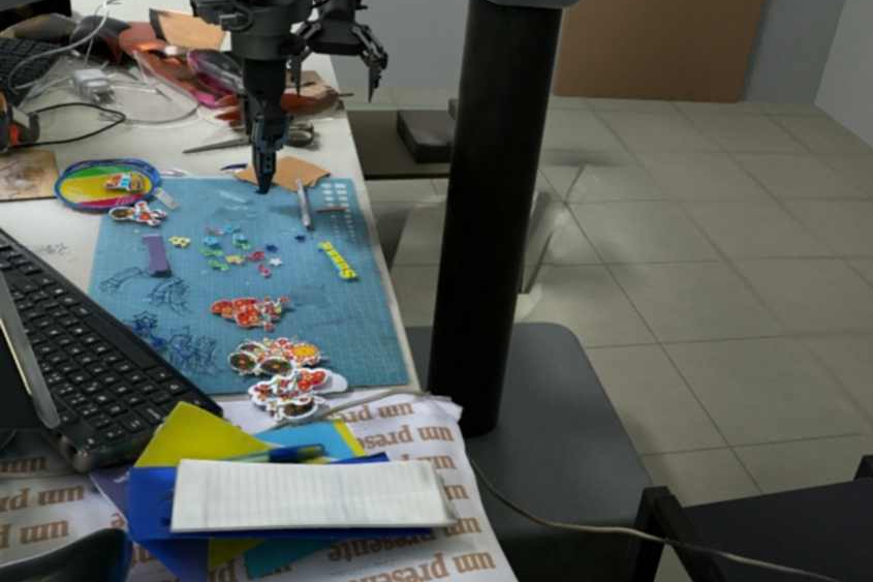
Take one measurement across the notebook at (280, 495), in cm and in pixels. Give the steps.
Actual span ≈ 20.7 cm
Edges: (174, 495), (446, 495)
Apparent span = 446 - 174 = 272 px
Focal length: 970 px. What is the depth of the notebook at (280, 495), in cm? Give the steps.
Depth = focal length × actual span / apparent span = 970 × 20.7 / 272 = 73.8 cm
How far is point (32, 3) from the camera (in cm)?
159.8
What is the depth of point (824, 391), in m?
2.339
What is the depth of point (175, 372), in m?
0.868
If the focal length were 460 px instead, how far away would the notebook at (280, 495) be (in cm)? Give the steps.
Depth = focal length × actual span / apparent span = 460 × 20.7 / 272 = 35.0 cm
